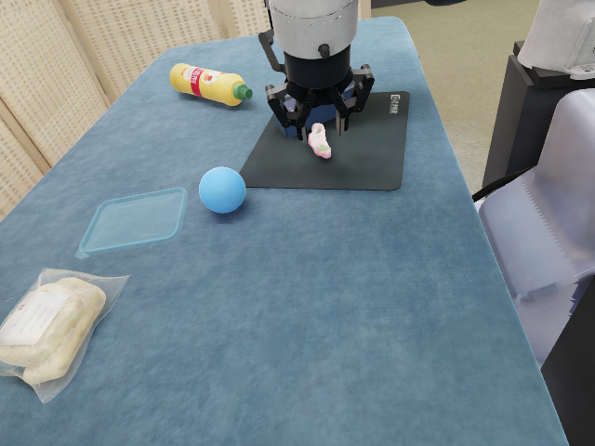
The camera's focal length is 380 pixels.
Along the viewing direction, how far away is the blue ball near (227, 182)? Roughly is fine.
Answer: 49 cm from the camera.
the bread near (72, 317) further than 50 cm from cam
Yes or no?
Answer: No.
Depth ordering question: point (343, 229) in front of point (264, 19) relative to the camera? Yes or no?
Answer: Yes.
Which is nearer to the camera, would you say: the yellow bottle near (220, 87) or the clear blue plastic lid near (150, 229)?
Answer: The clear blue plastic lid is in front.
